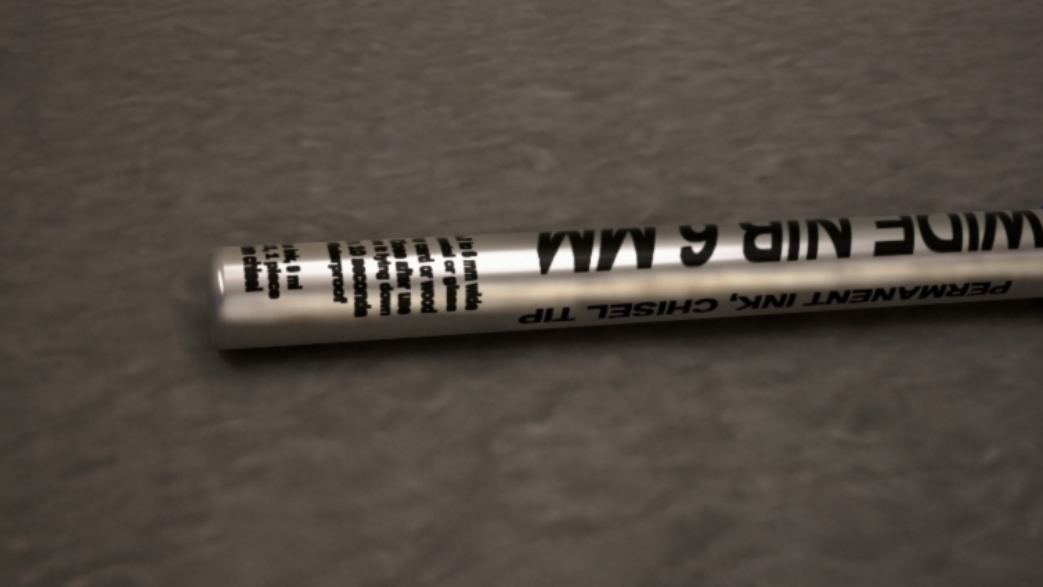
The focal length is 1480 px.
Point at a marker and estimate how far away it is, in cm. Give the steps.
Pixel: (1035, 249)
Endpoints: (648, 227), (653, 321)
Apparent size = √((653 - 648)² + (321 - 227)²) = 94 px
True size ≈ 1.2 cm
Depth = focal length × true size / apparent size = 1480 × 1.2 / 94 = 18.9 cm
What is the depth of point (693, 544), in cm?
16.6
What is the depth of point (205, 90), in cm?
24.6
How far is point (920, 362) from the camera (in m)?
0.201
